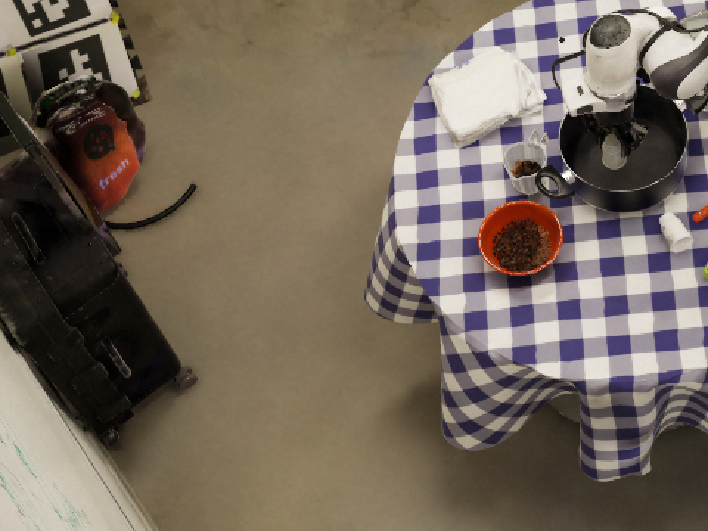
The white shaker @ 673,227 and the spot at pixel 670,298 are 0.4 feet apart.
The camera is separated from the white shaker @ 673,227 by 9.8 feet.
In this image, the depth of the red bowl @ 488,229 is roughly 10.1 feet.
